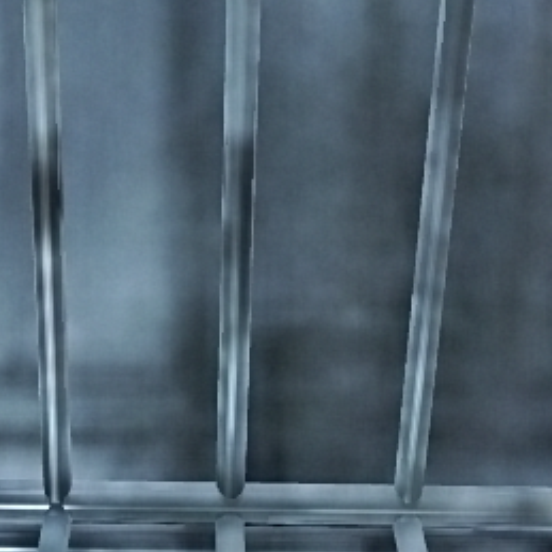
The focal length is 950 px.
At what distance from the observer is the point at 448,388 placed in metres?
0.152

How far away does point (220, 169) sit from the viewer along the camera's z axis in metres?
0.144

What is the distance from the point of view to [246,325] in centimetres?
12.0

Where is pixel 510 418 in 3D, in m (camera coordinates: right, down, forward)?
(0.037, 0.023, 0.154)

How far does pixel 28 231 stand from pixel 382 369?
5.8 cm

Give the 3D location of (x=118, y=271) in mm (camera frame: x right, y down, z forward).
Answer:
(-24, -1, 145)

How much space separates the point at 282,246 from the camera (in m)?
0.146

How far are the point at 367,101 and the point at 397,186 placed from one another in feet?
0.042

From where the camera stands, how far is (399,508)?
4.92 inches

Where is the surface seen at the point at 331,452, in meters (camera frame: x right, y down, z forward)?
(0.009, 0.029, 0.153)

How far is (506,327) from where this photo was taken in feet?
0.496

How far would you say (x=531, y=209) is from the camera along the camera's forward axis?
148 mm

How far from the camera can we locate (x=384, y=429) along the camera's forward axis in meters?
0.153

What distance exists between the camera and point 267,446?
152mm
